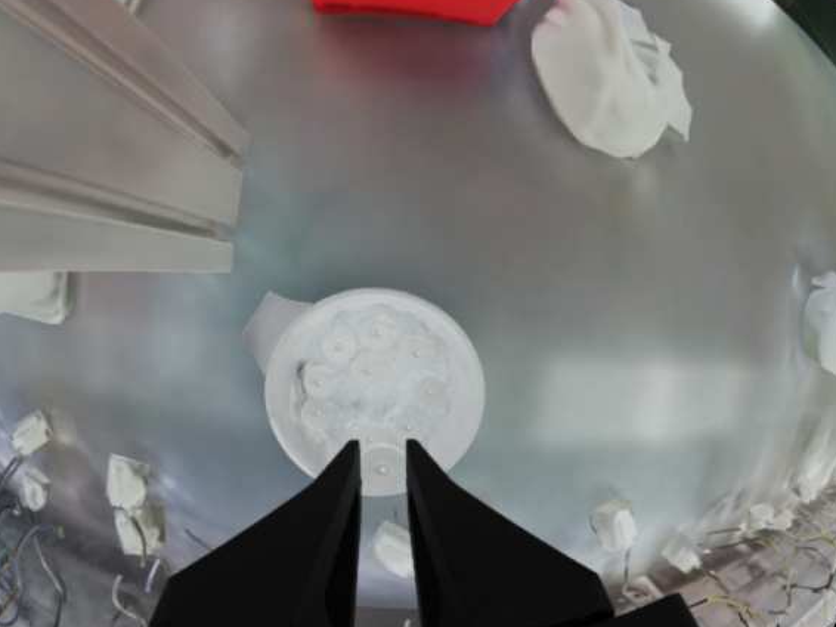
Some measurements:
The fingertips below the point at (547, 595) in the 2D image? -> No
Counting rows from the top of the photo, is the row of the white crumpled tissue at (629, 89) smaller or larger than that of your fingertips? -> Smaller
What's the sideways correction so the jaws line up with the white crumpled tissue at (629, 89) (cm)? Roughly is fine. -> Right 13 cm
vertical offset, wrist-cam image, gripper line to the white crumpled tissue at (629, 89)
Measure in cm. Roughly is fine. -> Up 14 cm
